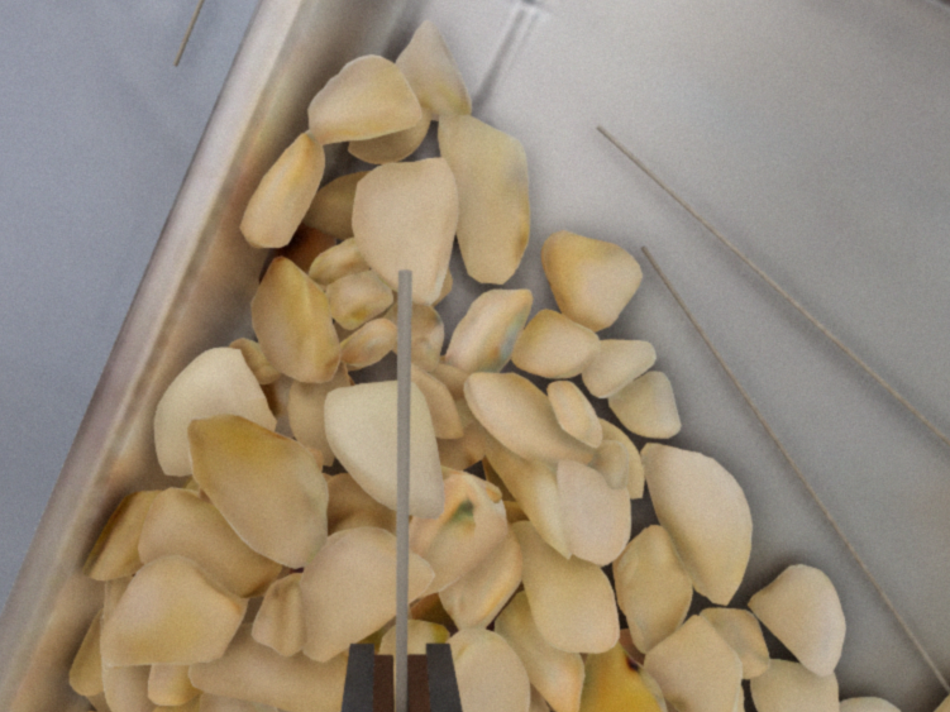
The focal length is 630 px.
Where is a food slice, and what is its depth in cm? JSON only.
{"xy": [297, 309], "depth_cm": 16.7}
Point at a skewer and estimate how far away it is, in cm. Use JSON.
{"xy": [401, 576], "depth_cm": 8.0}
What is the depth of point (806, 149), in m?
0.196
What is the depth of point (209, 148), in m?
0.154
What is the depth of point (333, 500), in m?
0.178
